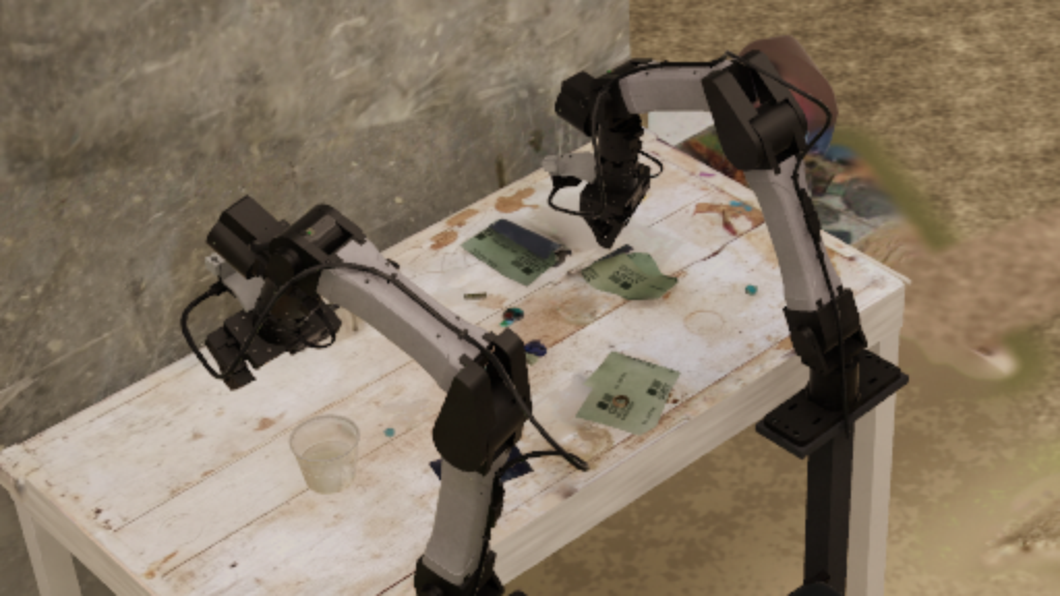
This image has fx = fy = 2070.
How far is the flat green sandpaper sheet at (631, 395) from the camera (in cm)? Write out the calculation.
Physical size ≈ 11.4 cm
Endpoints: (586, 381), (664, 405)
Size in the image = √((664 − 586)² + (405 − 381)²) = 82 px
Depth = focal length × physical size ÷ size in the image = 2070 × 11.4 ÷ 82 = 287.8 cm
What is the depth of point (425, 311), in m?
2.070
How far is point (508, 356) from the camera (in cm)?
206.6
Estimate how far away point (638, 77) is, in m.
2.643
